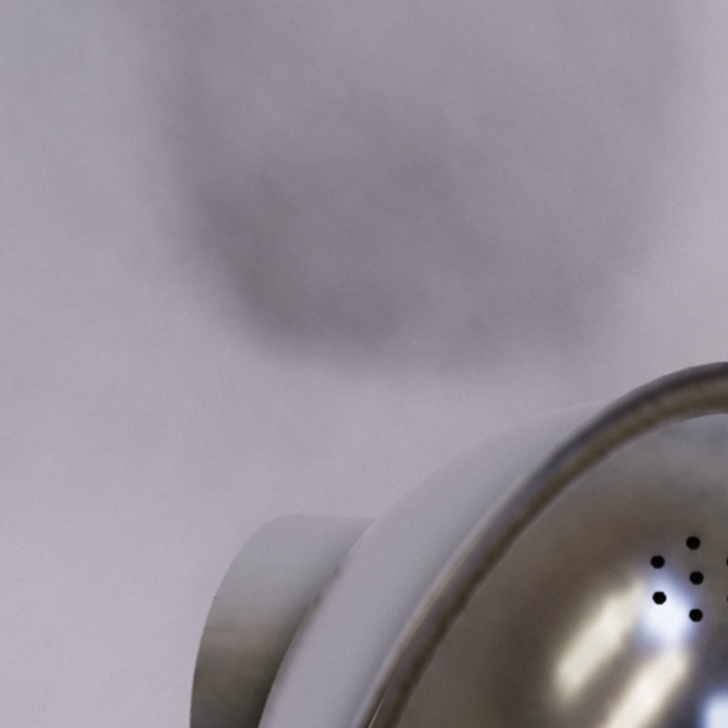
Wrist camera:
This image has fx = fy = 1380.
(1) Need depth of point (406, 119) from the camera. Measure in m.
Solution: 0.248
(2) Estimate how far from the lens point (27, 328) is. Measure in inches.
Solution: 8.9
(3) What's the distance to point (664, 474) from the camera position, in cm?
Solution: 17.7
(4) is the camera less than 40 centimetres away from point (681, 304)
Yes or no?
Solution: yes
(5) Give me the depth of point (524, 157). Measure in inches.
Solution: 10.2
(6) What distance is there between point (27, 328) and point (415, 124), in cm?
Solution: 7.7
